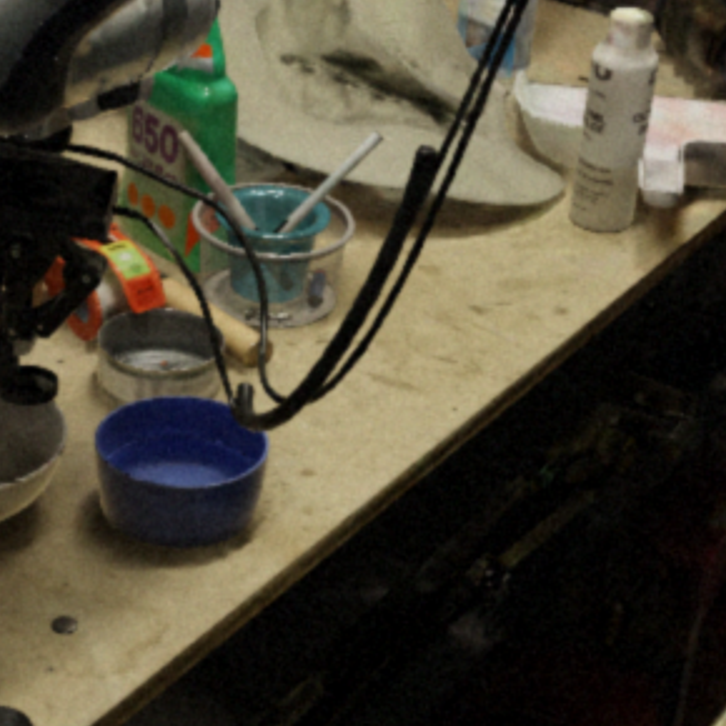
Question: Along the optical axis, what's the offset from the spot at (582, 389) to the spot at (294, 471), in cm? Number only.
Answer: -26

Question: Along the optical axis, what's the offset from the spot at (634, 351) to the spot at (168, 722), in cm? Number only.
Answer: -49

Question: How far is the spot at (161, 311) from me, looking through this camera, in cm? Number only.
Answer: 161

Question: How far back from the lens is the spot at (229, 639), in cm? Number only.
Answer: 139

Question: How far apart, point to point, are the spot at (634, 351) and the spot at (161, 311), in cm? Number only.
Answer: 42

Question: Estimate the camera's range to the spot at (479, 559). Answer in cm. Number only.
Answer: 170

